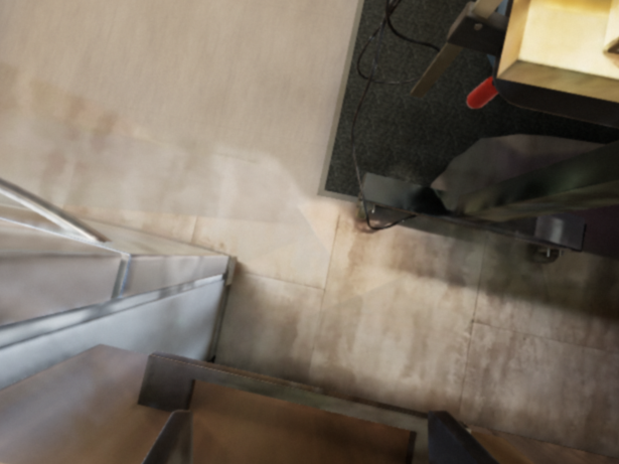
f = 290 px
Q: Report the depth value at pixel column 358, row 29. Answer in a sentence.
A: In camera coordinates, pixel column 358, row 29 has a depth of 1.021m.
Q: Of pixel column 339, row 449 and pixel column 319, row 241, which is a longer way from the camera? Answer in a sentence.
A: Seen from the camera, of pixel column 339, row 449 and pixel column 319, row 241 the further one is pixel column 319, row 241.
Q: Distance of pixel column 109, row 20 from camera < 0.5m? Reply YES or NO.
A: NO.
